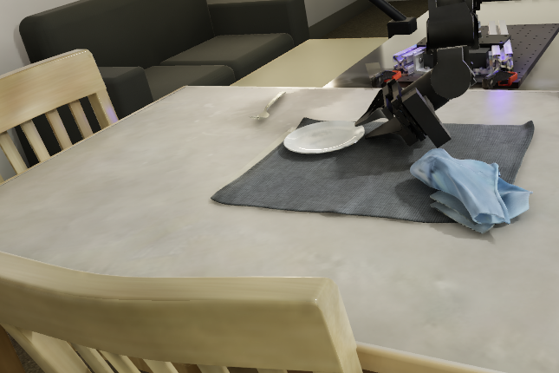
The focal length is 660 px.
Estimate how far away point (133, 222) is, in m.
0.972
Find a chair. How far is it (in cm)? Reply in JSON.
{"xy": [5, 104], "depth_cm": 133.1}
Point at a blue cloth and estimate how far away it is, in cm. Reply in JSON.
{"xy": [475, 193], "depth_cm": 81.6}
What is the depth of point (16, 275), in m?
0.616
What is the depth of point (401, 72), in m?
1.465
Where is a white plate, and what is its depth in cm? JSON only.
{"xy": [347, 130], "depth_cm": 114.4}
